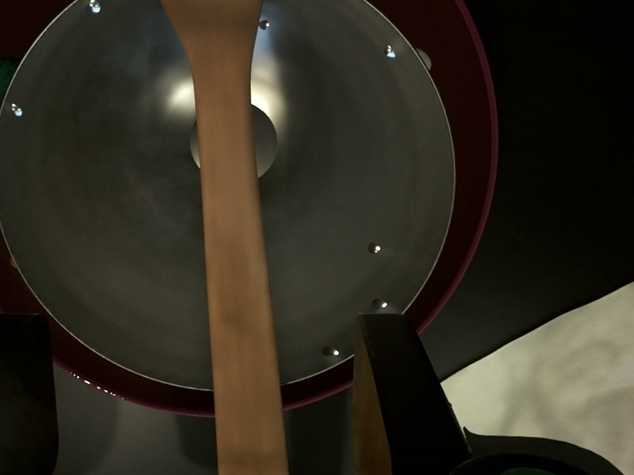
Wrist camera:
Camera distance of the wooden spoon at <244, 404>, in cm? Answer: Estimated at 19.8 centimeters.
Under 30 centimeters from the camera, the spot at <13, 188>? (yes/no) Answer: yes
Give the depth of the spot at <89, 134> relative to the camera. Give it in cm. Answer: About 21.1 centimeters.
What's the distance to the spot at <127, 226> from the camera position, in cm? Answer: Depth: 22.6 centimeters.
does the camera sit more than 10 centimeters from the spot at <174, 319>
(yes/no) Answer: yes
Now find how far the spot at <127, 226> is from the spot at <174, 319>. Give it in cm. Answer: It comes to 3.5 centimeters.
